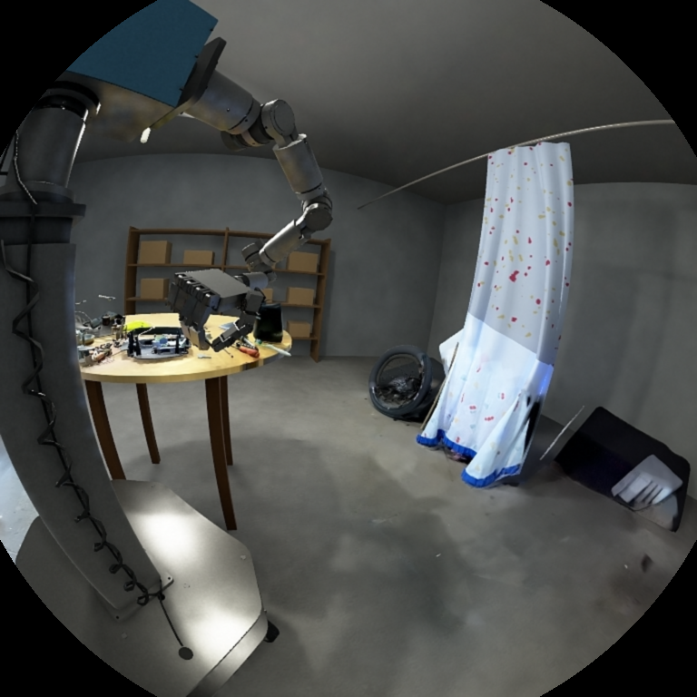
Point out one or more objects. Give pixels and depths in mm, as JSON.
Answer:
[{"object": "black plastic housing", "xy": [148, 350], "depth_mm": 613}]

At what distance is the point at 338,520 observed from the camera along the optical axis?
108.4 centimetres

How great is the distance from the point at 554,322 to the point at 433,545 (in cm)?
126.8

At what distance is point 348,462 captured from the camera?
154.7 cm

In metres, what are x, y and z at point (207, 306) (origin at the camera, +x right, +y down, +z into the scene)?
(-0.262, -0.078, 0.458)

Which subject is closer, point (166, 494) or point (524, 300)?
point (166, 494)

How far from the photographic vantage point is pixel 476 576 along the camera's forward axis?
758mm

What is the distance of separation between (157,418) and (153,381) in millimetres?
1511

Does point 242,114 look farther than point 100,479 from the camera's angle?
Yes

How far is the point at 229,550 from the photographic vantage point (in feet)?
1.54

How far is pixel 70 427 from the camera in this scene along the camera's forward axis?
0.21 meters

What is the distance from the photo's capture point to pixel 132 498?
512 millimetres

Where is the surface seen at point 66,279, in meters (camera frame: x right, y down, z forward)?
(-0.320, -0.078, 0.185)

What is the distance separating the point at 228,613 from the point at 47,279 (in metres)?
0.61

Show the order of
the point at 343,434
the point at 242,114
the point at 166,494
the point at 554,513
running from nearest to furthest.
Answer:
1. the point at 242,114
2. the point at 166,494
3. the point at 554,513
4. the point at 343,434

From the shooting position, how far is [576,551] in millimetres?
747

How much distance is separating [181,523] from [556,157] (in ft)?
7.47

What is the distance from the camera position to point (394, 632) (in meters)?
0.55
